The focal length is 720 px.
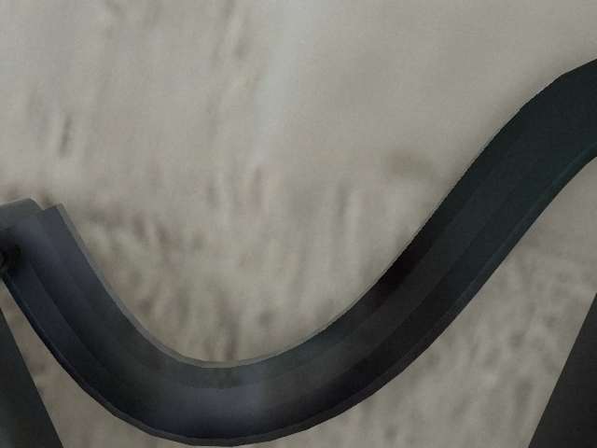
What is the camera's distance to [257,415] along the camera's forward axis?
82 millimetres

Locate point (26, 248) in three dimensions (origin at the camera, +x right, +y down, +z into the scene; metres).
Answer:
(-0.030, 0.003, 0.079)

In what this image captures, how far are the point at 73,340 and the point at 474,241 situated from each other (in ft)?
0.151

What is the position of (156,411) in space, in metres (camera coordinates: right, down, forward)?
(-0.016, 0.021, 0.082)

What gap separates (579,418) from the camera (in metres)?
0.084

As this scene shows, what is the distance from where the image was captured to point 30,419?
91 mm

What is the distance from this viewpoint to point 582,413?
0.084m

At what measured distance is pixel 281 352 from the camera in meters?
0.085

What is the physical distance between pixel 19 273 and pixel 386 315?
4.1 cm

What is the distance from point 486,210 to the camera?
0.255 feet

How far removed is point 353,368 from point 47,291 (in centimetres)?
3.5

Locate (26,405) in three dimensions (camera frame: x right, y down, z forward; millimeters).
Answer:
(-35, 23, 91)

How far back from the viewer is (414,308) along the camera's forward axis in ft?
0.260

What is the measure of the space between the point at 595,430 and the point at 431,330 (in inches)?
0.84

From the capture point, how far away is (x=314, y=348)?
0.083 meters

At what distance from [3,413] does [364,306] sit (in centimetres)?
4.5

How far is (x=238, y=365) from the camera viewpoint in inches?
3.35
